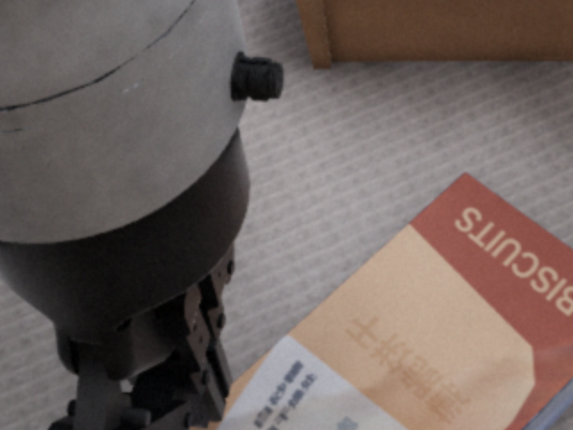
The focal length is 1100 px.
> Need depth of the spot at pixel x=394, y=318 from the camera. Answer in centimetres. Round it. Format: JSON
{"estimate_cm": 45}
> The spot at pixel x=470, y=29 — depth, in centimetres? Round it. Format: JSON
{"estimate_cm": 54}
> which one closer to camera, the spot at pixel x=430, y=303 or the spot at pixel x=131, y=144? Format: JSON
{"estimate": "spot at pixel x=131, y=144"}
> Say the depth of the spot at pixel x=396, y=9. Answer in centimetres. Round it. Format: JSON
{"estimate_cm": 53}
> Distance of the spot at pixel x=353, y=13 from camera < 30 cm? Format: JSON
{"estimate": false}
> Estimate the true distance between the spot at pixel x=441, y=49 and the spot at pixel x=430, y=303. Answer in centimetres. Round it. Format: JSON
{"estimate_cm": 16}
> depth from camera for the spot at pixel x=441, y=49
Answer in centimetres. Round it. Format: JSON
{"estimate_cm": 56}
